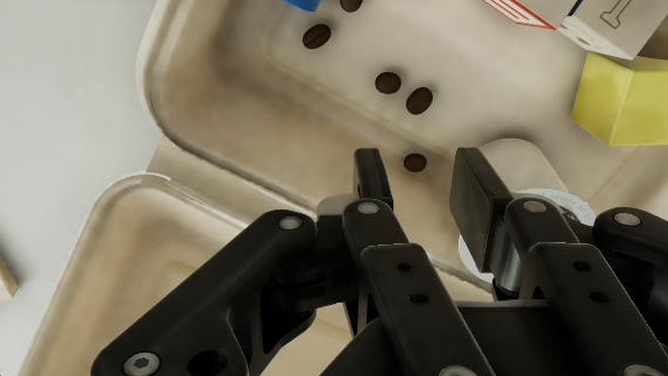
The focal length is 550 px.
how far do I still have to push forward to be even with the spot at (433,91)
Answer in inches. 2.6 inches.
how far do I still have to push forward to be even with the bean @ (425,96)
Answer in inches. 2.4 inches.
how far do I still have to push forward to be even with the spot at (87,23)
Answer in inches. 2.7 inches.
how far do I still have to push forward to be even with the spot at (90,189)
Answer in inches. 2.8 inches.
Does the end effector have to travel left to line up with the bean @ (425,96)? no
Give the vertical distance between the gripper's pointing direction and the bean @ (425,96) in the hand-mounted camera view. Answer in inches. That's 0.3 inches up, gripper frame.
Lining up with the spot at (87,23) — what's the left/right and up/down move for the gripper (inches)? 4.7 inches left and 1.3 inches up should do it.
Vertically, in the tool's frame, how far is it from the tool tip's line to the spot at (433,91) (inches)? Shift 0.3 inches up to line up.
